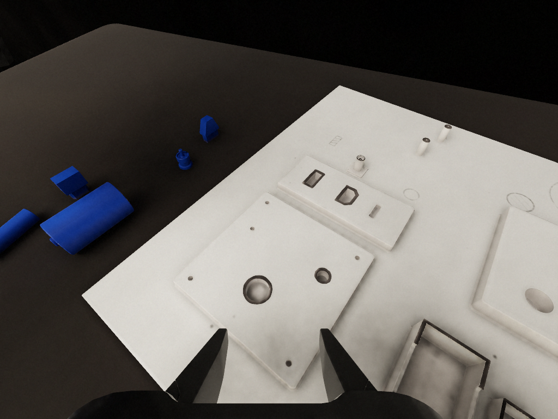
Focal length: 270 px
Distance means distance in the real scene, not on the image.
How far off is the point at (173, 150) from the point at (16, 261)?
16.9 cm
How far off is the small blue stepped cylinder at (182, 155) from the thin blue cylinder at (11, 227)?
15.4 cm
How far off is the blue block at (206, 127) from the large blue cylinder at (70, 231)?
16.3 cm
How far off is the point at (186, 278) from the point at (417, 288)?
17.3 cm
How far off is the point at (454, 211) from the point at (337, 307)?
15.1 cm
